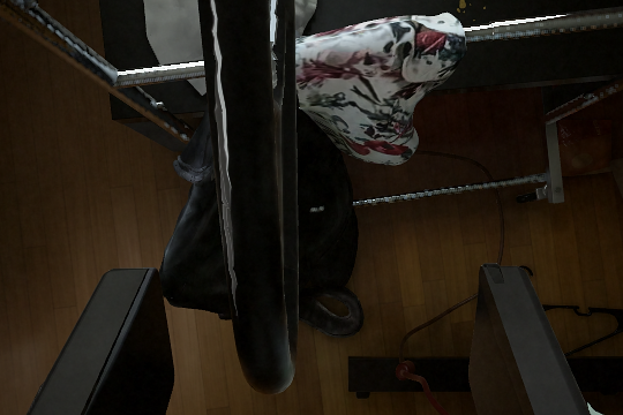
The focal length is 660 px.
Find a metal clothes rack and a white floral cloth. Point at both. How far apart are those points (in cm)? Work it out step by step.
Metal clothes rack: pixel (43, 25), depth ≈ 47.9 cm
White floral cloth: pixel (366, 74), depth ≈ 69.7 cm
Gap in the image plane ≈ 24.4 cm
Depth gap = 69.7 - 47.9 = 21.8 cm
Distance = √(gap in the image plane² + depth gap²) = √(24.4² + 21.8²) = 32.7 cm
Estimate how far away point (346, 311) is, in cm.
152.0
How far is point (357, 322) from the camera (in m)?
1.475
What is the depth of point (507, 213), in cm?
153.4
